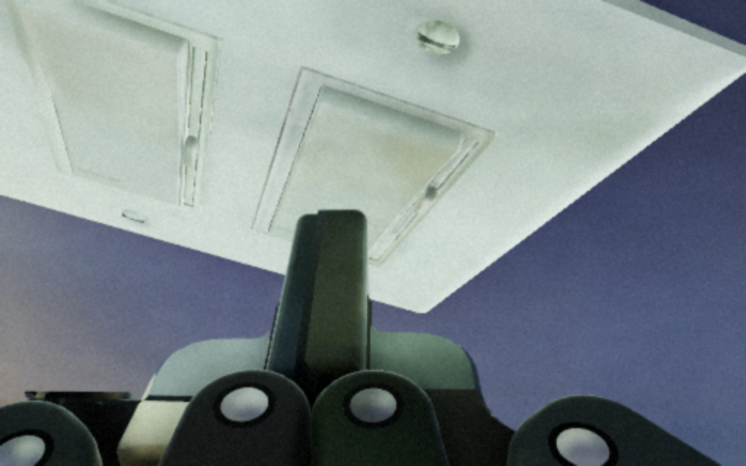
The image puts the dimmer slider near <432, 194> at a depth of 12.6 cm.
To reach the rocker near <123, 133>, the hand has to go left.
Relative to the end effector, the dimmer slider near <432, 194> falls on the right.
The lateral shift required before the jaws line up with the spot at <95, 69> is 4.0 cm to the left.
To center the spot at <198, 16> on the tool axis, the gripper moves 1.9 cm to the left and 3.7 cm up.
The depth of the rocker near <123, 133> is 13.0 cm.
In the left-right direction, the spot at <459, 195> is displaced from the claw by 2.3 cm to the right.
Along the tool axis, the spot at <95, 69> sits beyond the tool tip by 1.8 cm.
